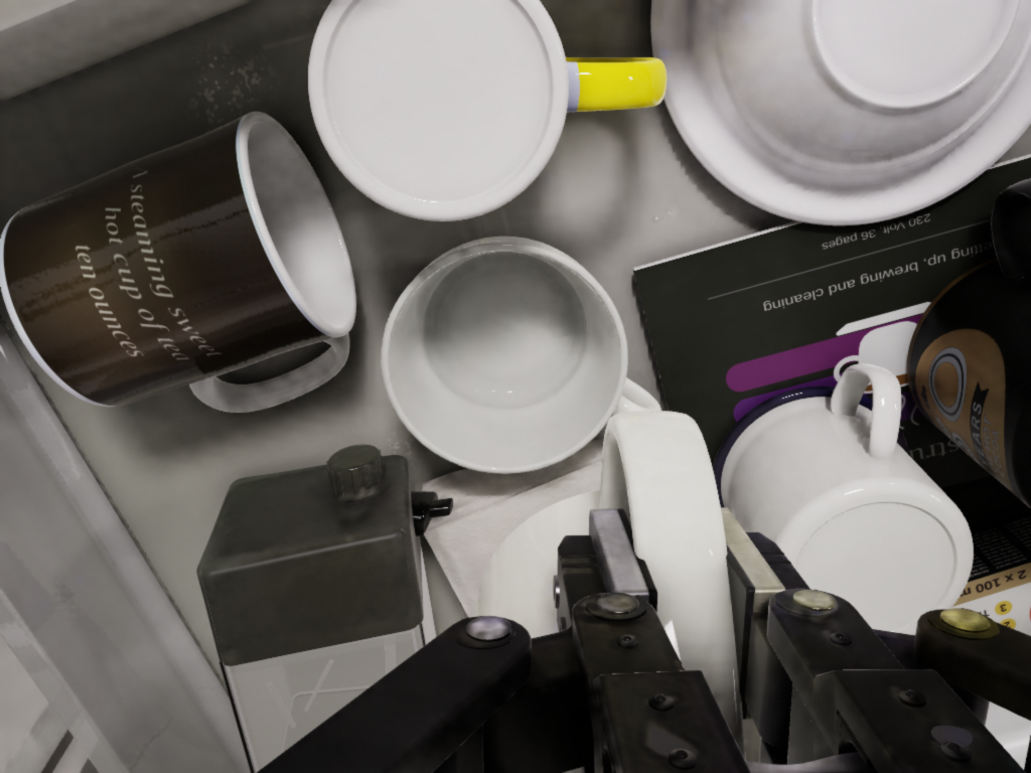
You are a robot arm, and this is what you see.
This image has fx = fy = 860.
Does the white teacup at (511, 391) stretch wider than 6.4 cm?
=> yes
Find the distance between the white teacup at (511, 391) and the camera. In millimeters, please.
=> Maybe 396 mm.
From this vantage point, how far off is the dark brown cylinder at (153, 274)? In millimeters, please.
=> It's about 293 mm away.
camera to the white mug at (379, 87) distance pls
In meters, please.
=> About 0.263 m from the camera.
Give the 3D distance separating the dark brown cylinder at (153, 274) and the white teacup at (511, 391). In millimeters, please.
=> Estimated: 165 mm.
